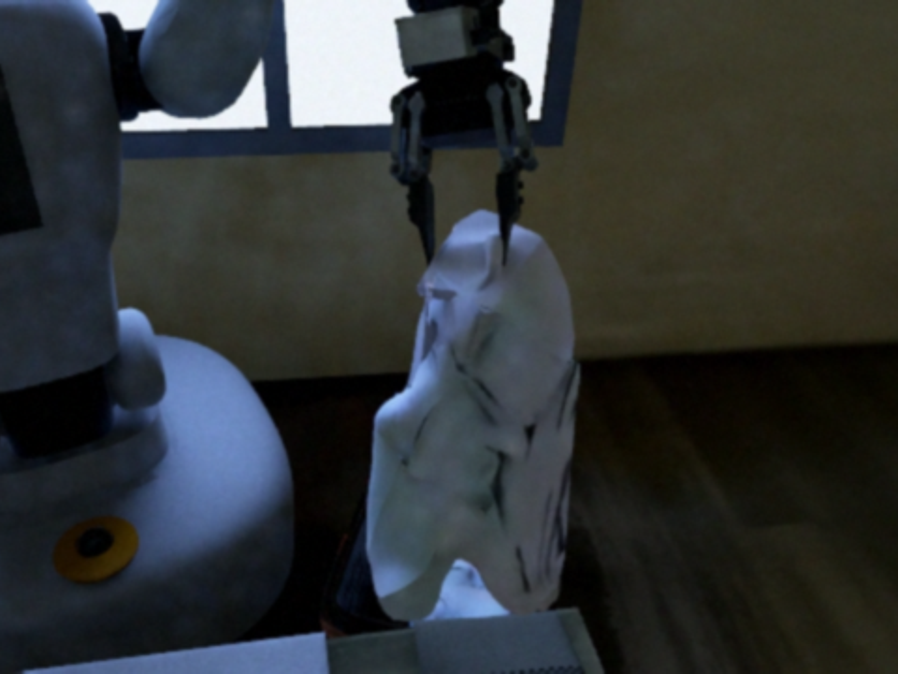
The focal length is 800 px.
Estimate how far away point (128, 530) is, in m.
0.960
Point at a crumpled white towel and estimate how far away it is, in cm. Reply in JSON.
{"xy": [477, 345], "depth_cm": 50.2}
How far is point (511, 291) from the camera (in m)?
0.502
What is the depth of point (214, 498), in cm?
101.2
